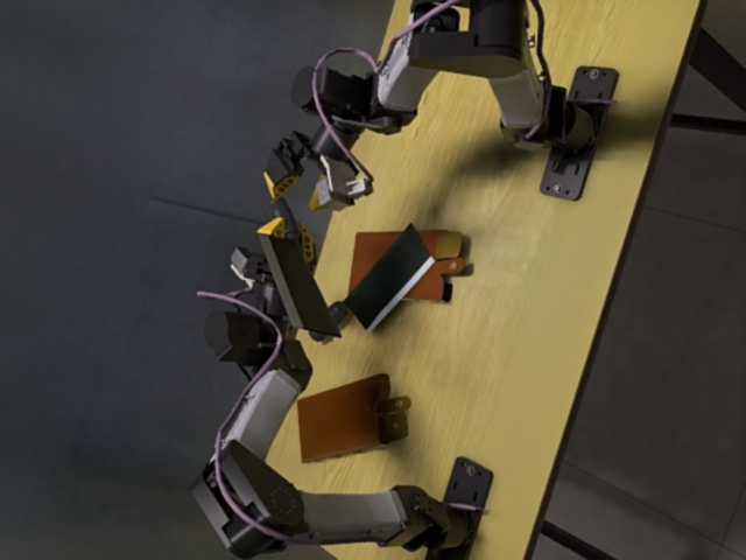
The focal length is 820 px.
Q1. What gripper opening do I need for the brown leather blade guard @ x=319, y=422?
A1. 0.1 m.

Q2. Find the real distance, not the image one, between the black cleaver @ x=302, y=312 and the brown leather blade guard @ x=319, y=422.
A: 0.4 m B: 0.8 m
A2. A

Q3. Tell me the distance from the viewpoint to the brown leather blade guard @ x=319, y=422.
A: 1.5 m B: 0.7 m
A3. A

